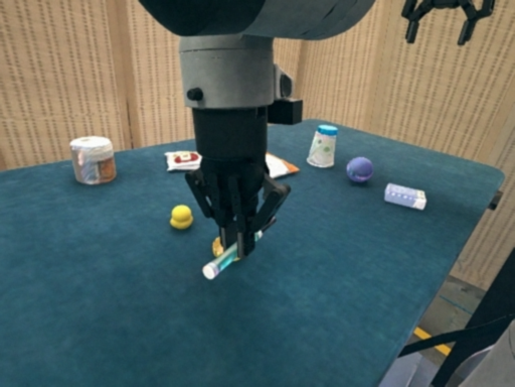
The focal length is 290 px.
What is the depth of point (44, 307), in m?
0.305
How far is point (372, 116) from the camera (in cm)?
142.0
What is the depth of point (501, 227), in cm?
129.1
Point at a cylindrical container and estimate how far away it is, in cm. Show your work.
Location: (101, 171)
Opposite edges: (91, 149), (96, 184)
Span in the image = √((96 - 91)² + (184 - 149)²) = 35 px
Real span ≈ 6.8 cm
Distance from the camera = focal length × real span / span in the image = 290 × 6.8 / 35 = 56.3 cm
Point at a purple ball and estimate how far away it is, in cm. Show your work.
Location: (361, 170)
Opposite edges: (347, 169), (373, 169)
Span in the image = 373 - 347 = 26 px
Real span ≈ 5.5 cm
Distance from the camera = focal length × real span / span in the image = 290 × 5.5 / 26 = 61.3 cm
